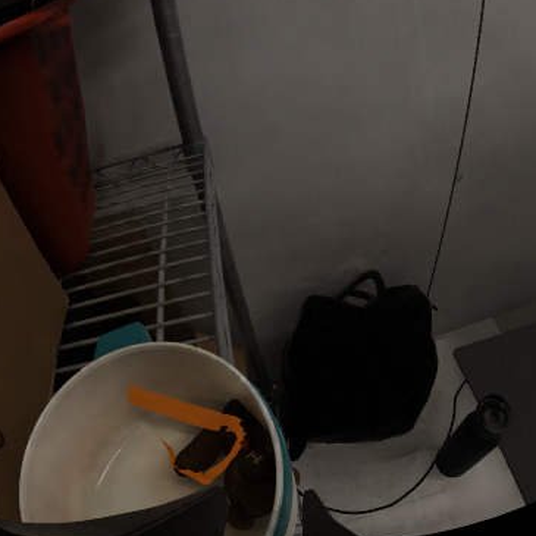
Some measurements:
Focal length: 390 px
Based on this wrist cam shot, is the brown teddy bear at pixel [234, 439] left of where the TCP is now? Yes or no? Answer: Yes
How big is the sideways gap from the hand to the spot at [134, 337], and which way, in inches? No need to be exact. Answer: 3 in to the left
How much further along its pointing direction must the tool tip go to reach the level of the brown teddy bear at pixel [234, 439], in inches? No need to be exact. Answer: ~2 in
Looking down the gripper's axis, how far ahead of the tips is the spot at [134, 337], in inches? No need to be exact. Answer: ~3 in
